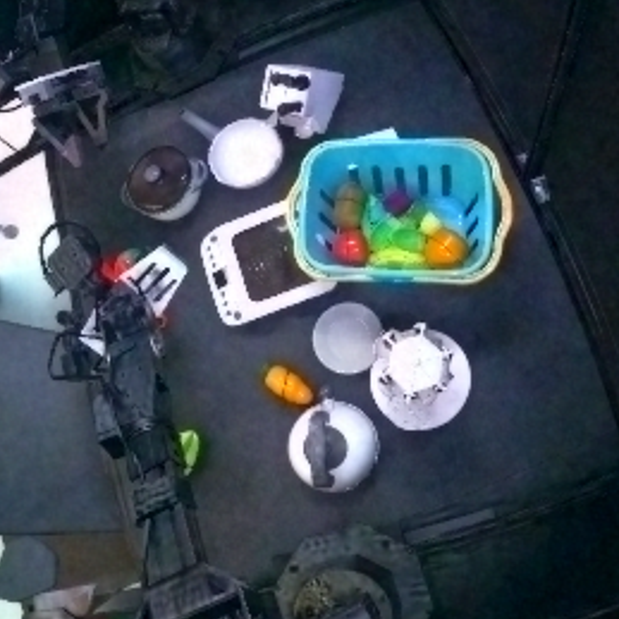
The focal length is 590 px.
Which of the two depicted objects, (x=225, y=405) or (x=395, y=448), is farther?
(x=225, y=405)

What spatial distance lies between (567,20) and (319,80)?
424 mm

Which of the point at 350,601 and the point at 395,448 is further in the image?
the point at 395,448

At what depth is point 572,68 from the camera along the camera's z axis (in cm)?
50.9

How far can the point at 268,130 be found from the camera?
903 millimetres

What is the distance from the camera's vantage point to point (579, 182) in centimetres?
64.5

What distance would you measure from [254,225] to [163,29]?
378 millimetres

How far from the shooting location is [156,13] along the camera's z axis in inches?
32.87

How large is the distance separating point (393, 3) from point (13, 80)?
63.6 cm

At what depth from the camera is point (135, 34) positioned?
2.938 feet

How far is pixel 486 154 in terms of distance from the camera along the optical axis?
0.706 meters

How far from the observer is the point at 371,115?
88.7cm

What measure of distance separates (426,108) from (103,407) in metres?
0.658

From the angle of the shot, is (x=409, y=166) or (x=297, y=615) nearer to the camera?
(x=297, y=615)

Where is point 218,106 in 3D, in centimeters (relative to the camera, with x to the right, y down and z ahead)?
(-15.0, -34.5, 95.0)

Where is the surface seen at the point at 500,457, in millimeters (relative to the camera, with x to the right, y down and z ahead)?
(261, 199, 754)

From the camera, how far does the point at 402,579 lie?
2.343 ft
